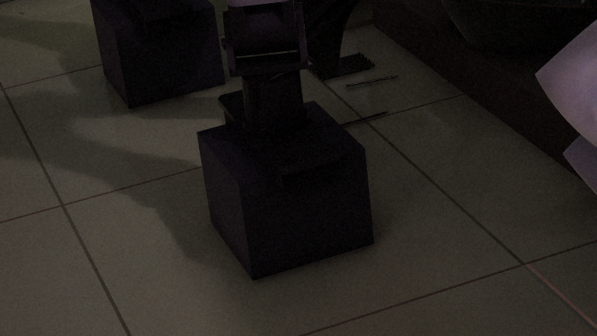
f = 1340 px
Work out how far the spot at pixel (228, 12) is from the spot at pixel (326, 28). Report lengths in m.
0.27 m.

What's the distance from my viewpoint to the spot at pixel (96, 47) in m?
2.04 m.

Tell me the distance between the camera and the spot at pixel (81, 18). Report lengths in m.
2.16 m.

Is distance camera to the spot at pixel (211, 22) smaller than 1 m?
No.

